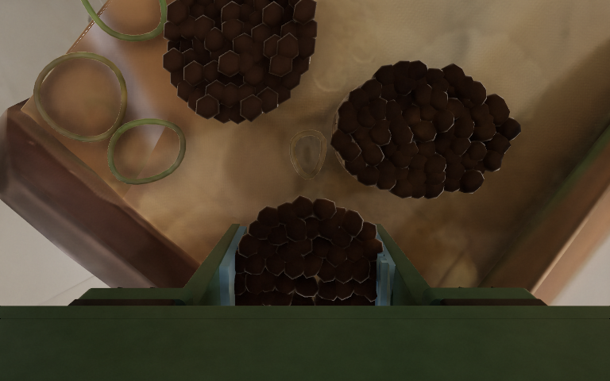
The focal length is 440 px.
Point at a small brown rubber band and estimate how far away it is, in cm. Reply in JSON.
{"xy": [315, 171], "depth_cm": 21.2}
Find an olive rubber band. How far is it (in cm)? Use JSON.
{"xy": [87, 56], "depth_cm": 20.1}
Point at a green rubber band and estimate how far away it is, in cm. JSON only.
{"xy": [123, 37], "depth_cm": 19.9}
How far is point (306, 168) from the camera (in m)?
0.216
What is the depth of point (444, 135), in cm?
15.8
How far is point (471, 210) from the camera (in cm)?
22.0
